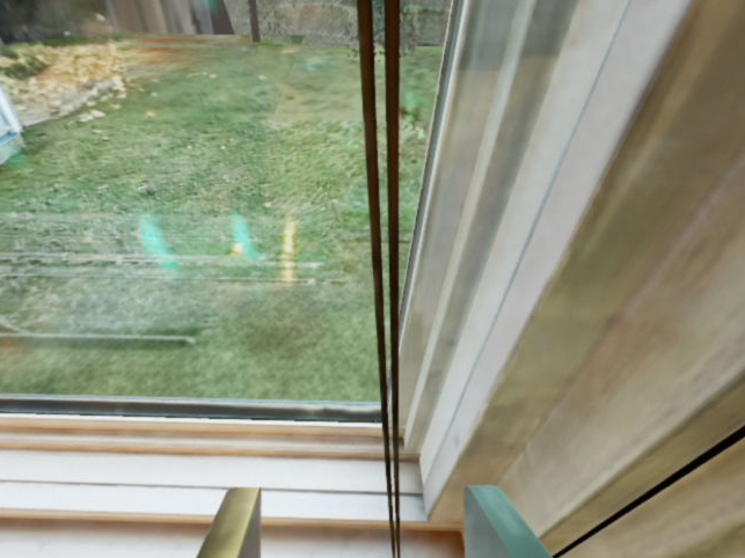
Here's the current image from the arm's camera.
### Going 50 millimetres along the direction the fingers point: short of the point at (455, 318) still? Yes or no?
yes

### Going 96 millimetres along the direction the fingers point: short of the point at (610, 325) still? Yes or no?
no

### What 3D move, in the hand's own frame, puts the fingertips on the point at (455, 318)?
right by 2.3 inches, then up by 1.3 inches, then forward by 4.4 inches

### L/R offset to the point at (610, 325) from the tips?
right by 3.6 inches

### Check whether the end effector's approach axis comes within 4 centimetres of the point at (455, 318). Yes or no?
no

